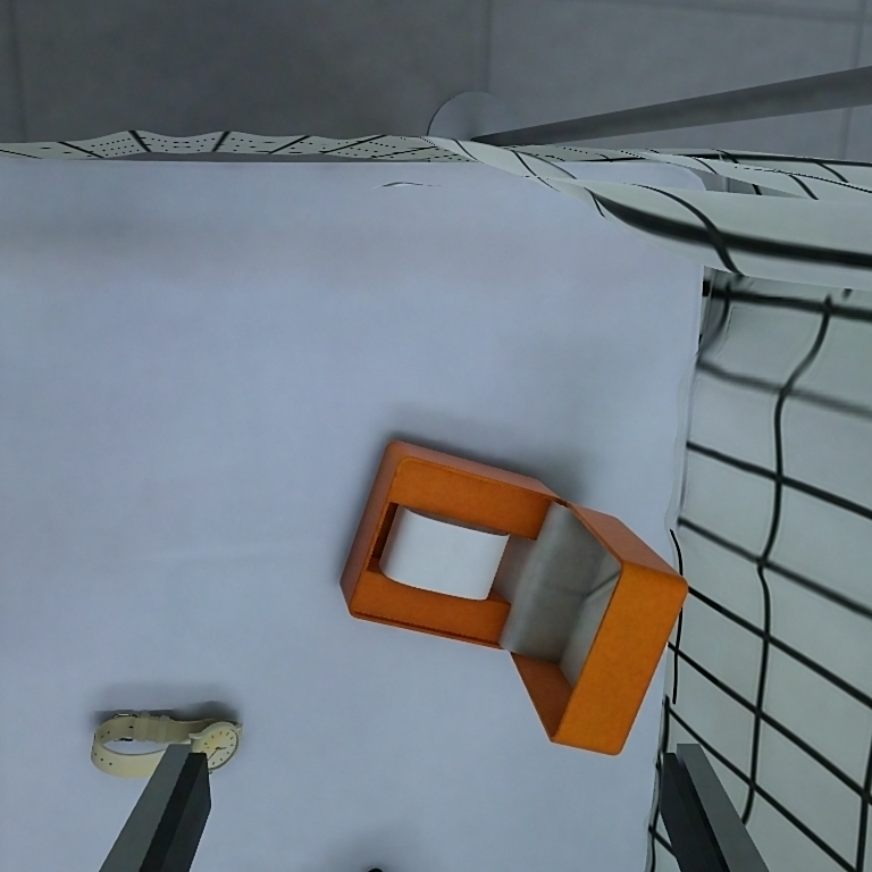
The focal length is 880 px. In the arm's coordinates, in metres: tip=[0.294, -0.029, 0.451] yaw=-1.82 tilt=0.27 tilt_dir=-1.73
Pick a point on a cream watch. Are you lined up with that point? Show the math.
Cream watch: pixel (225, 744)
Going straight down, the gripper lands at: (264, 376)
Offset right in the picture ≈ -0.037 m
Offset up in the picture ≈ -0.220 m
Picture right, in the arm's axes = (cos(yaw), sin(yaw)) = (cos(-1.82), sin(-1.82)) = (-0.247, -0.969)
Picture up, in the arm's axes = (-sin(yaw), cos(yaw)) = (0.969, -0.247)
Move = offset right × picture right + offset up × picture up = -0.037 × (-0.247, -0.969) + (-0.220) × (0.969, -0.247) = (-0.204, 0.090) m
Target = tip + move = (0.294, -0.029) + (-0.204, 0.090) = (0.090, 0.061) m
Length of the move = √((-0.204)² + 0.090²) = 0.223 m
Lined up (within 0.02 m)? 0.223 ≥ 0.02, so no
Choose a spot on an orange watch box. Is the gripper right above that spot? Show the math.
Orange watch box: pixel (596, 636)
Going straight down, the gripper lands at: (264, 376)
Offset right in the picture ≈ 0.144 m
Offset up in the picture ≈ -0.110 m
Picture right, in the arm's axes = (cos(yaw), sin(yaw)) = (cos(-1.82), sin(-1.82)) = (-0.247, -0.969)
Picture up, in the arm's axes = (-sin(yaw), cos(yaw)) = (0.969, -0.247)
Move = offset right × picture right + offset up × picture up = 0.144 × (-0.247, -0.969) + (-0.110) × (0.969, -0.247) = (-0.142, -0.112) m
Target = tip + move = (0.294, -0.029) + (-0.142, -0.112) = (0.152, -0.141) m
Length of the move = √((-0.142)² + (-0.112)²) = 0.181 m
Lined up (within 0.02 m)? 0.181 ≥ 0.02, so no
